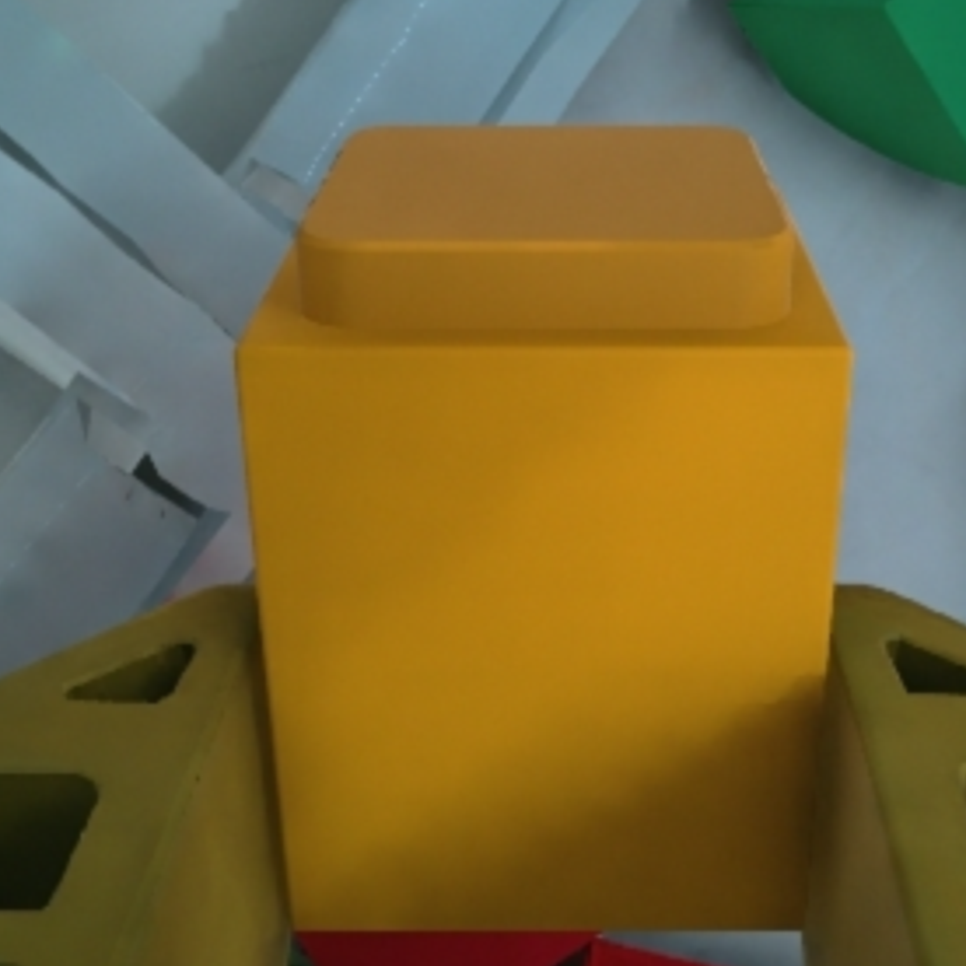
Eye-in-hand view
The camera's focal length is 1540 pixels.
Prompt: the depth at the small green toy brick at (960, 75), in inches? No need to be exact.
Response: 7 inches.

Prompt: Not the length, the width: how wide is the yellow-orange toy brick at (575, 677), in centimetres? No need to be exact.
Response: 3 centimetres.

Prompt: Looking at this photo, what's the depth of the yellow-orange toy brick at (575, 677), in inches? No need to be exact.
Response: 3 inches.

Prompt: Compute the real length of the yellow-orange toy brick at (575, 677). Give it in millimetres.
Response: 50 millimetres.

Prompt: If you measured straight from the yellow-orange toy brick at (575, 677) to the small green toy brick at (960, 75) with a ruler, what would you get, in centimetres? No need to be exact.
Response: 13 centimetres.

